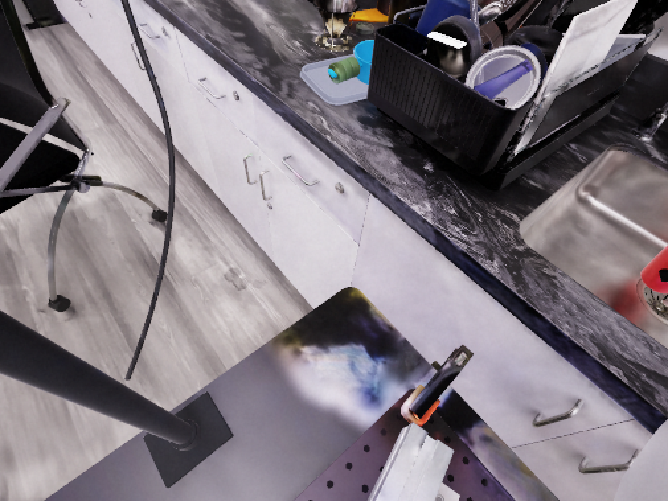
Give an estimate of the distance between the spot at (610, 410) and the kitchen drawer @ (237, 105). Answer in cm.
Around 94.8 cm.
i need the depth for the office chair @ (20, 90)
Answer in cm.
Around 107.3 cm.
I need to know which is nearer the camera, the kitchen drawer @ (237, 105) or the cutlery caddy @ (402, 79).
The cutlery caddy.
Guess how far the red cup @ (664, 287) is from the lens. Answer in cm.
Around 61.7 cm.
From this vantage point, how far off is the spot at (62, 459)? Answer in cm.
Around 104.4 cm.
